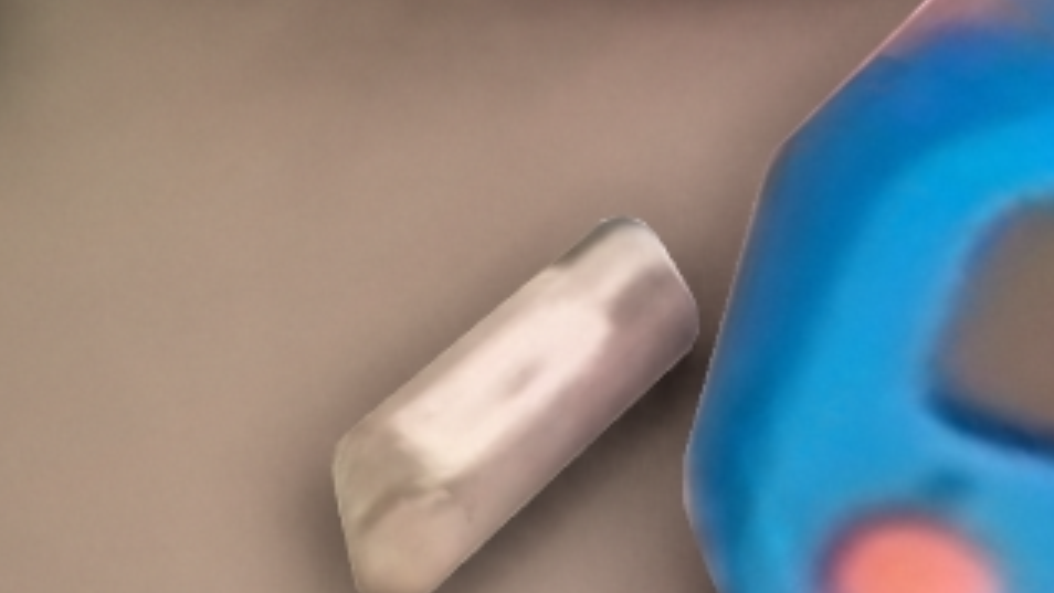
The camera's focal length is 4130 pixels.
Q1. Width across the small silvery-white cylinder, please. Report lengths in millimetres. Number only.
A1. 12

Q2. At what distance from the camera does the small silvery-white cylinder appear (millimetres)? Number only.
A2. 287

